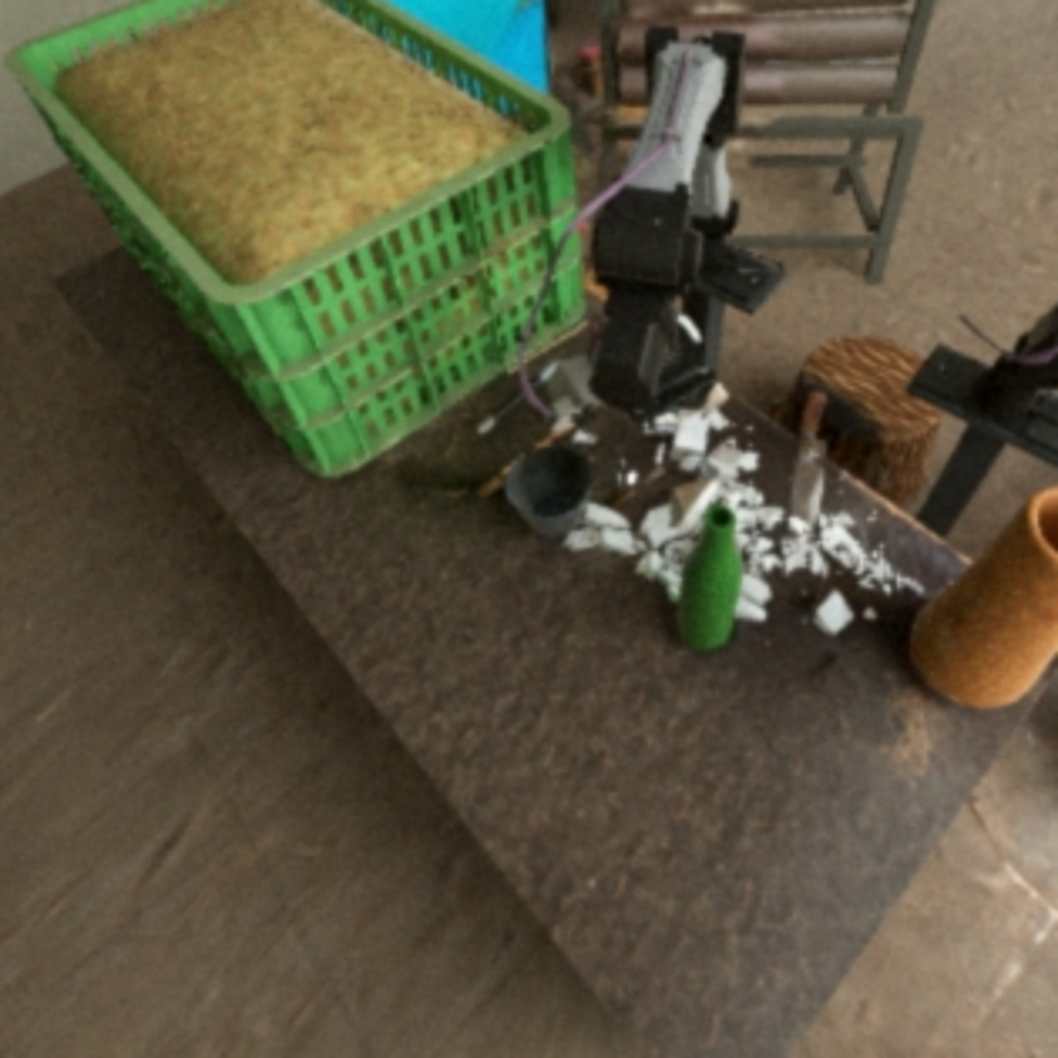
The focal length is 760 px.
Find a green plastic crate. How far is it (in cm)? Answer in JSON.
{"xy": [290, 350], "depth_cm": 76.2}
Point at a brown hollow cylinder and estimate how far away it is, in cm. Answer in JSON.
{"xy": [992, 653], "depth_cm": 66.0}
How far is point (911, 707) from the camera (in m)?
0.743
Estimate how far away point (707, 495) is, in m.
0.865
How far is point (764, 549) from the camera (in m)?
0.840
